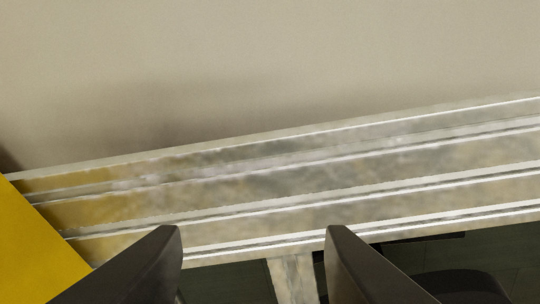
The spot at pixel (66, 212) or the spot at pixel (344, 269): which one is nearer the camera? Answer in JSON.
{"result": "spot at pixel (344, 269)"}
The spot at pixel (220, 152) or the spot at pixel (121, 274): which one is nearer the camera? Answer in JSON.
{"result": "spot at pixel (121, 274)"}
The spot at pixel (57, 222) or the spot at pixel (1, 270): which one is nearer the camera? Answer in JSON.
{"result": "spot at pixel (1, 270)"}
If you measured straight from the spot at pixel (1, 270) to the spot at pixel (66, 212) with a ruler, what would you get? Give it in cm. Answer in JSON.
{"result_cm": 4.7}
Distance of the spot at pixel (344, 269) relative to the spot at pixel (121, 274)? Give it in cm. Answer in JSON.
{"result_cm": 3.8}
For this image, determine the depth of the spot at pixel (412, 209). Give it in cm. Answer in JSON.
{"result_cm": 22.3}
